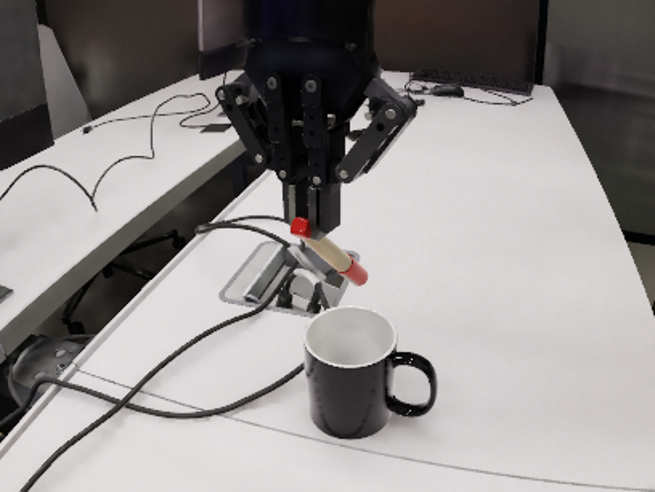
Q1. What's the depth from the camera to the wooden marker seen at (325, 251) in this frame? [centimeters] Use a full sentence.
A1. The z-distance from the camera to the wooden marker seen at (325, 251) is 34.2 cm.

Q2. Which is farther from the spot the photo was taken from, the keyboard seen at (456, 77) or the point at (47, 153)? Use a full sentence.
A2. Comparing the point at (47, 153) and the keyboard seen at (456, 77), the more distant object is the keyboard seen at (456, 77).

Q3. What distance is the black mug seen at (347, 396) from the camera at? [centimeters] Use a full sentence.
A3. The camera is separated from the black mug seen at (347, 396) by 40.7 cm.

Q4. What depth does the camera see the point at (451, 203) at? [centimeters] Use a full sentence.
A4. The distance from the camera to the point at (451, 203) is 86.6 cm.

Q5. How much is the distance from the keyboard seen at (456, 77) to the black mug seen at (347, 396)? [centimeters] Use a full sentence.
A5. The keyboard seen at (456, 77) and the black mug seen at (347, 396) are 160.6 cm apart.

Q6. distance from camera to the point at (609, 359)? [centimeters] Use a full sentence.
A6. From the viewpoint of this photo, the point at (609, 359) is 50.8 cm away.

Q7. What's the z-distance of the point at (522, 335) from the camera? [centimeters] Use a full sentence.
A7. The z-distance from the camera to the point at (522, 335) is 55.6 cm.

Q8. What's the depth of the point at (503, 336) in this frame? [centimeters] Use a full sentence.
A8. Seen from the camera, the point at (503, 336) lies at a depth of 55.6 cm.

